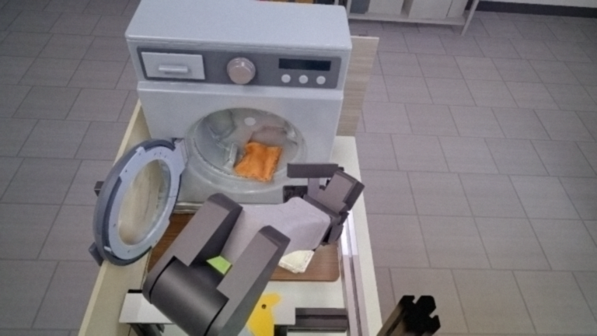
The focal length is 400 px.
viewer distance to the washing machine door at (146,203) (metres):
0.8
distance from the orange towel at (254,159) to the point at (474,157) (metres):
1.9
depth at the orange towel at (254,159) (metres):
1.0
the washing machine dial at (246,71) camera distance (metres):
0.7
